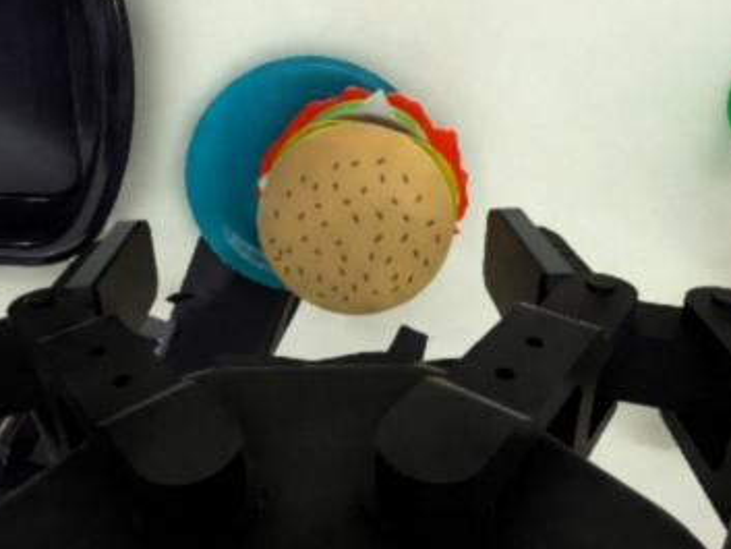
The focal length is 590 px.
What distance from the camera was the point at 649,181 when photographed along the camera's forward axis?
27.0 cm

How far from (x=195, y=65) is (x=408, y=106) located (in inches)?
3.35

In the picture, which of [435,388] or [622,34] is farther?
[622,34]

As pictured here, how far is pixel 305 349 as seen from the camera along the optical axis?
11.30 inches

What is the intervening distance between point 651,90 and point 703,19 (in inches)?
1.22

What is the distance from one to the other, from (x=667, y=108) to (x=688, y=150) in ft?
0.072

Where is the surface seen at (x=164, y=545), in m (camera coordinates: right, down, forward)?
(-0.021, 0.028, 0.062)

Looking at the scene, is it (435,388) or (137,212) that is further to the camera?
(137,212)

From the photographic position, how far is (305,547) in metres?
0.064

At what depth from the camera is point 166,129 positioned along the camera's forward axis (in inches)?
9.06

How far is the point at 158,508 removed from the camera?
0.061m

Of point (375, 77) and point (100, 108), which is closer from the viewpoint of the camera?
point (100, 108)

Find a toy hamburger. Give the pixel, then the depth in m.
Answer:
[386, 228], 0.185 m

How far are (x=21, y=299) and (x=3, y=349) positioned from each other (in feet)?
0.033

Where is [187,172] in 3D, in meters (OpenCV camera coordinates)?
(-0.072, -0.041, 0.229)

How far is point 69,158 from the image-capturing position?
22.8cm

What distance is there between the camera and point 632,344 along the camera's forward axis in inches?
4.24

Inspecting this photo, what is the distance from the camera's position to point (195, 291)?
0.869ft
